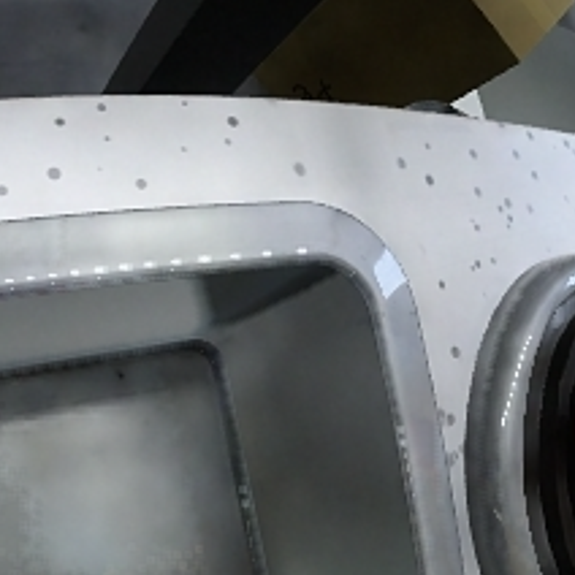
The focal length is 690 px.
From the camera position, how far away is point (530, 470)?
0.575 feet

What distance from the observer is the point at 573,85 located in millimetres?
1359

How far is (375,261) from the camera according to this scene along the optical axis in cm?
16.8

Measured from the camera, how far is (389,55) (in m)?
0.75

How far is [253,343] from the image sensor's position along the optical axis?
20.0 cm

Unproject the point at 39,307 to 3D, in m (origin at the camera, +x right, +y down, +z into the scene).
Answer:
(-0.050, 0.003, 0.132)

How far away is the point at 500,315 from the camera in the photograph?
0.18 metres

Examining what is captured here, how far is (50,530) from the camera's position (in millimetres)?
175

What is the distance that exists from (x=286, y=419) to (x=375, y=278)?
0.170ft

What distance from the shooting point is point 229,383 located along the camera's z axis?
212mm

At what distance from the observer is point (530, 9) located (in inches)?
27.60

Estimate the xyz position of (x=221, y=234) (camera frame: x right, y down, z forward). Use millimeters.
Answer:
(-14, -11, 146)

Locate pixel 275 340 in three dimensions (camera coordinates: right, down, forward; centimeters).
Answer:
(-0.3, 1.5, 19.3)
